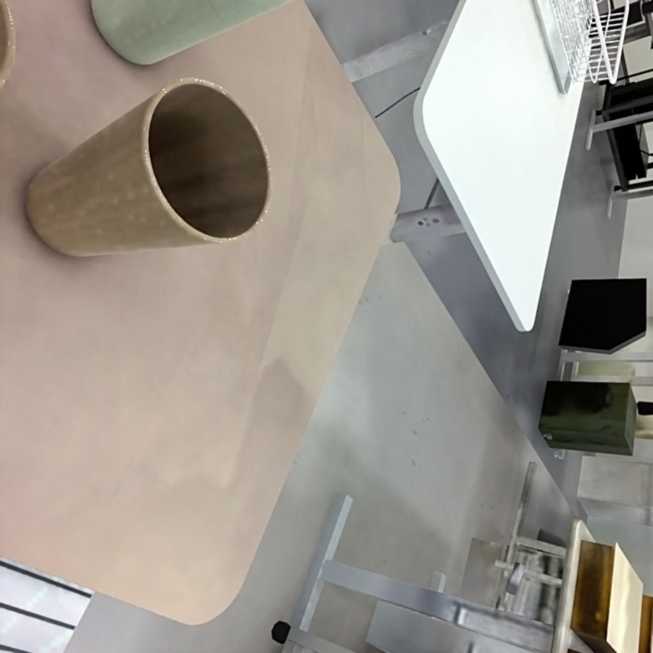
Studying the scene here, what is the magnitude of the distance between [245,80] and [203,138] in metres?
0.230

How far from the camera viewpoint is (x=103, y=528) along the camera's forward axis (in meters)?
0.405

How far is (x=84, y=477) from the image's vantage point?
1.295 feet

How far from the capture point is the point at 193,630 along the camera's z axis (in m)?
1.535

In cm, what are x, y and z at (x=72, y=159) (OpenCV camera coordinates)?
(-15.0, -9.9, 32.2)

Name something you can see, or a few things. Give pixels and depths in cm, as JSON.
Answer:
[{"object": "dish rack", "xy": [562, 42], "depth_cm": 134.7}, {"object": "brown cup", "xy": [121, 190], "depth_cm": 28.4}, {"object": "box", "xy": [607, 608], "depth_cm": 132.9}]

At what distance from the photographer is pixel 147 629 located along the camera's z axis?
1.424m

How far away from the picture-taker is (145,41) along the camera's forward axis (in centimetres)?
40.4

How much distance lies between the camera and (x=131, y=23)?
1.290 feet

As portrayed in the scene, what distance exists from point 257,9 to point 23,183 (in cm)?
19.5

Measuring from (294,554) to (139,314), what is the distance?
1.638m

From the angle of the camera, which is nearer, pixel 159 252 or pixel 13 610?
pixel 159 252

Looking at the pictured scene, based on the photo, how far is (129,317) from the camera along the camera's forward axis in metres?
0.427

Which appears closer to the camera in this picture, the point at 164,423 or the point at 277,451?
the point at 164,423

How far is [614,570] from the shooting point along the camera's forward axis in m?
1.362

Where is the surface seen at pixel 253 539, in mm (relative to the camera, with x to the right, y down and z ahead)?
(-70, 203, 520)

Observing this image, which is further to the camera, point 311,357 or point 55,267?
point 311,357

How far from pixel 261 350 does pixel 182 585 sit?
0.711 ft
